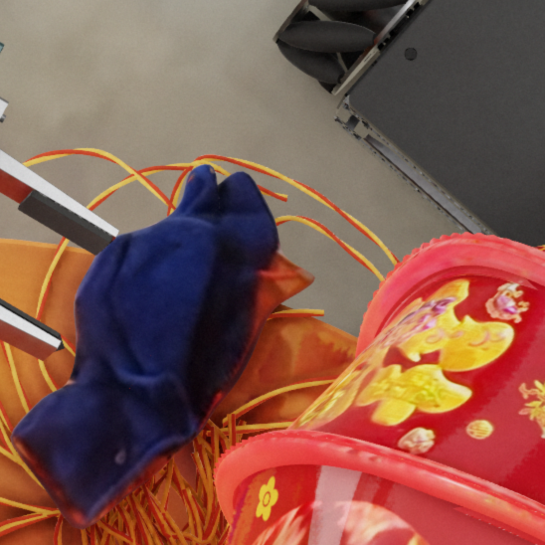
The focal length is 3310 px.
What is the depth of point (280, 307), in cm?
206.0
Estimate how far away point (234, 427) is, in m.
2.033
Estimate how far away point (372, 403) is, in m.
1.682
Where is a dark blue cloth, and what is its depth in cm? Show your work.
Position in the image: (99, 426)
Edges: (41, 485), (261, 192)
Size in pixels = √((261 - 41)² + (485 - 192)²) = 366 px
Actual size ≈ 23.2 cm
Distance = focal length × actual size / size in pixels = 3310 × 23.2 / 366 = 209.8 cm
